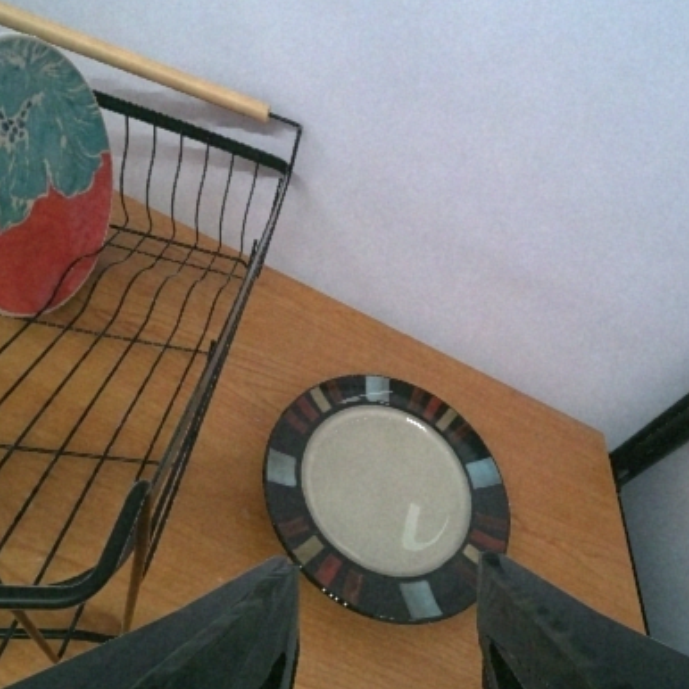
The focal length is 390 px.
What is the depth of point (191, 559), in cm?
26.7
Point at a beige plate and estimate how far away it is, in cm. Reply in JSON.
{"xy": [361, 473], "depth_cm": 35.2}
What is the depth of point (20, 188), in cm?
31.8
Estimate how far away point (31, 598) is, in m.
0.088
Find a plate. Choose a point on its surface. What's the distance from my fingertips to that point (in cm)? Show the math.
Where the fingertips would meet: pixel (388, 587), depth ≈ 7.6 cm
Plate: pixel (9, 207), depth ≈ 31.1 cm
Ahead = object depth - fingertip depth = 31.1 - 7.6 = 23.5 cm
Right of the fingertips ≈ -30.2 cm
Down from the fingertips ≈ -14.8 cm
Straight-line distance = √(ahead² + right² + down²) = √(23.5² + (-30.2)² + (-14.8)²) = 41.0 cm
